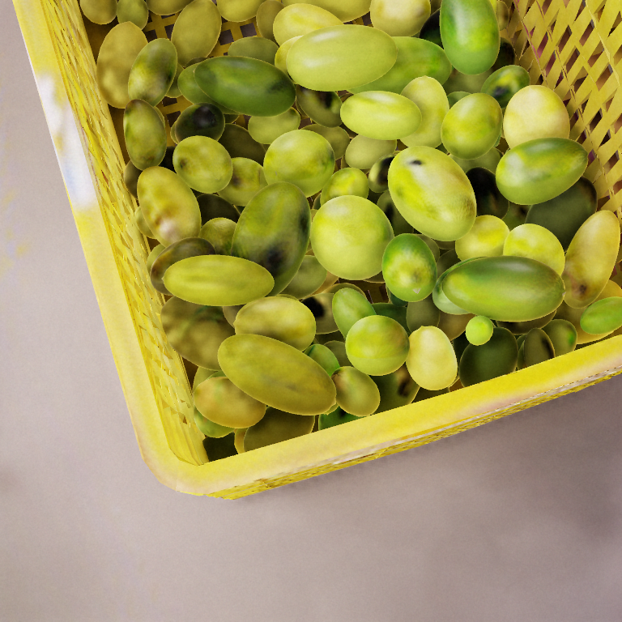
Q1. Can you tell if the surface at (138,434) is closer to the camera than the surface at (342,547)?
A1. Yes.

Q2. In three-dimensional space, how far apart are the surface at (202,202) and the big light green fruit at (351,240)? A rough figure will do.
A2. About 14 centimeters.

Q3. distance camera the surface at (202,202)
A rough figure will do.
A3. About 74 centimeters.

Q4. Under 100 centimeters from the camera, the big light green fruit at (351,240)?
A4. Yes.

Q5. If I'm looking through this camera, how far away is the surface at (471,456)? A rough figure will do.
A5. About 77 centimeters.

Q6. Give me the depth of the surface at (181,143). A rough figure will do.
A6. About 71 centimeters.

